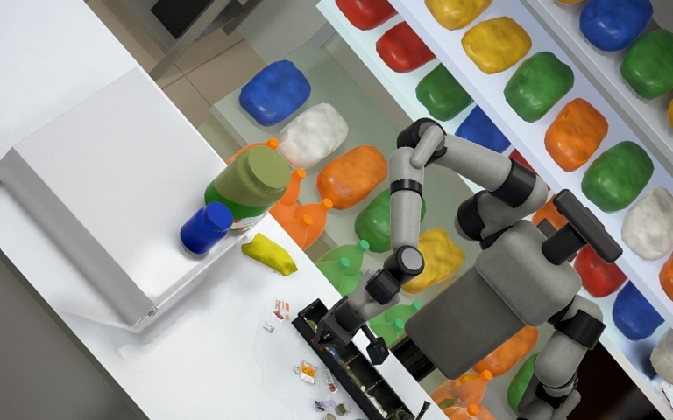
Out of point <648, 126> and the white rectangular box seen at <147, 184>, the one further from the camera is point <648, 126>.
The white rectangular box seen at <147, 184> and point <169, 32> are 1.90 m apart.
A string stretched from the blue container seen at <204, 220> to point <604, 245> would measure 0.84 m.
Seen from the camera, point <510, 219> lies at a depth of 3.99 m.
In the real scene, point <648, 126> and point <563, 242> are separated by 1.06 m, point to point.
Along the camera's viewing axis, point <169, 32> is 5.56 m out.
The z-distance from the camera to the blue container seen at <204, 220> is 3.64 m.
